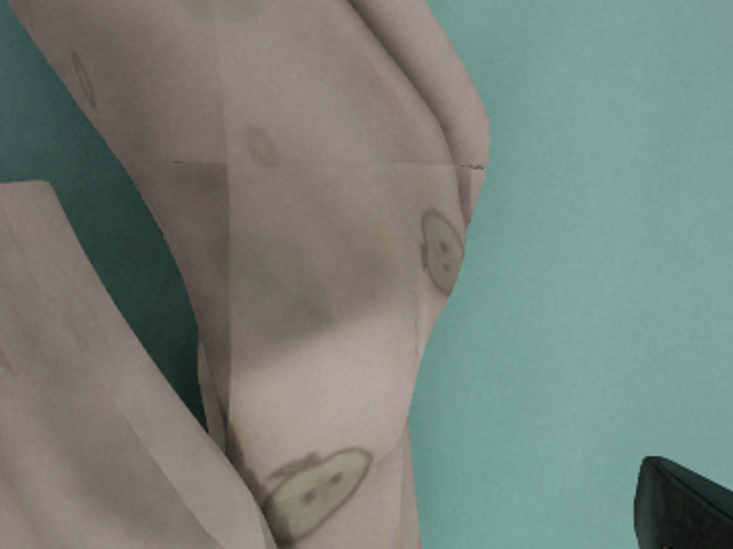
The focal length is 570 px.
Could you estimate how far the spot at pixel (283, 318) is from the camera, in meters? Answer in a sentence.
Seen from the camera, the spot at pixel (283, 318) lies at a depth of 0.076 meters.

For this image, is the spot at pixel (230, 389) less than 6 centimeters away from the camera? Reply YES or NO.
NO.

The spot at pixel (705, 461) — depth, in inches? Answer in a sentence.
The estimated depth of the spot at pixel (705, 461) from the camera is 7.5 inches.

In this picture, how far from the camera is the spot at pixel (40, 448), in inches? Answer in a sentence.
In camera coordinates, the spot at pixel (40, 448) has a depth of 2.7 inches.

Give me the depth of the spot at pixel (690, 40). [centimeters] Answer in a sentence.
The z-distance from the camera to the spot at pixel (690, 40) is 14.6 centimeters.

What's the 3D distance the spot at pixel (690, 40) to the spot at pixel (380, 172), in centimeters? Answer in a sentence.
The segment joining the spot at pixel (690, 40) and the spot at pixel (380, 172) has a length of 11.2 centimeters.

